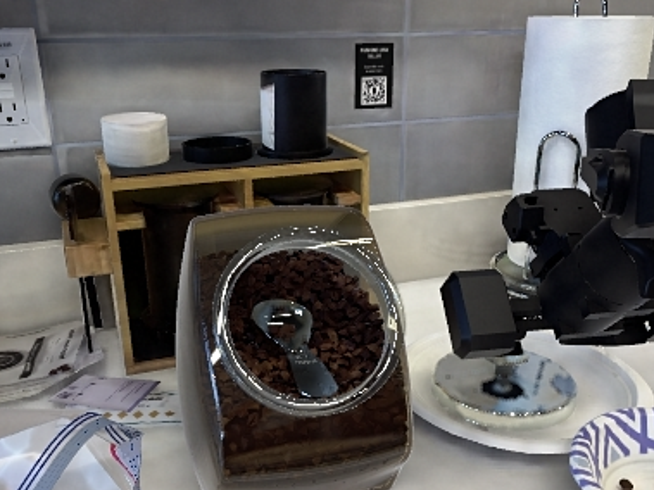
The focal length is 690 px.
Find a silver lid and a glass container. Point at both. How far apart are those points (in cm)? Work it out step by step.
Silver lid: at (484, 402), depth ≈ 58.2 cm
Glass container: at (254, 464), depth ≈ 41.9 cm
Gap in the image plane ≈ 17.8 cm
Depth gap = 58.2 − 41.9 = 16.3 cm
Total distance = √(gap in the image plane² + depth gap²) = √(17.8² + 16.3²) = 24.1 cm
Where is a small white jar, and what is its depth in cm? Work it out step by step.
Location: (126, 133)
Edges: (103, 139), (166, 139)
Size in pixels = 166 − 103 = 63 px
Real size ≈ 5.9 cm
Distance from the camera = focal length × real size / size in pixels = 690 × 5.9 / 63 = 64.6 cm
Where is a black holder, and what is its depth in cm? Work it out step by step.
Location: (294, 90)
Edges: (260, 114), (327, 114)
Size in pixels = 327 − 260 = 67 px
Real size ≈ 6.8 cm
Distance from the camera = focal length × real size / size in pixels = 690 × 6.8 / 67 = 70.0 cm
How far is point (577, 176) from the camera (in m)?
0.74
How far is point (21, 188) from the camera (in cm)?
71.2
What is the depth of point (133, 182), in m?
0.61
